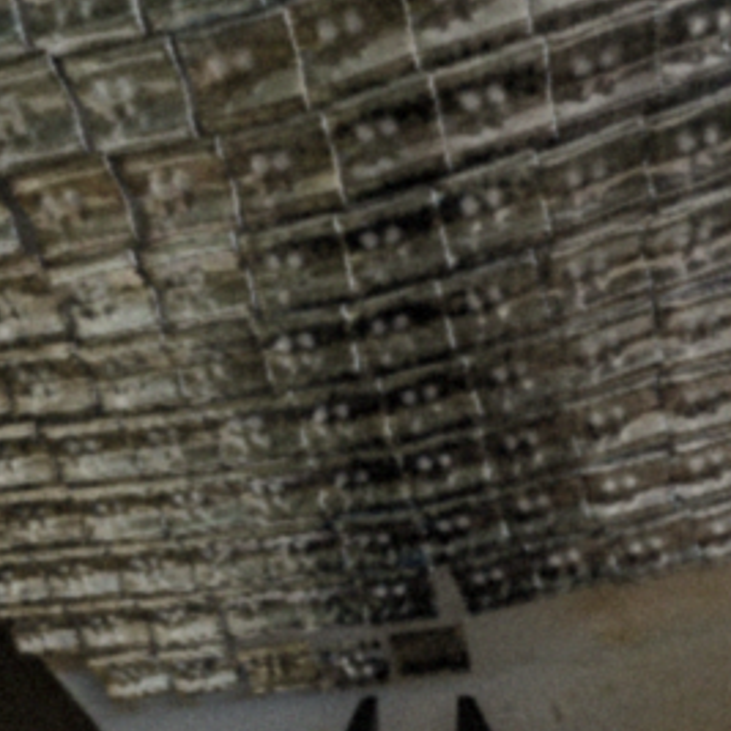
Query: What's the 3D distance point (721, 138) to point (633, 559), in inches? Roughly is fine. Say it as you would aloud.
Result: three inches
Query: Point (206, 412) or point (721, 138), farther from camera?
Result: point (206, 412)
Query: Of the two, point (127, 466) and point (97, 704), which is closest to the camera?
Result: point (127, 466)
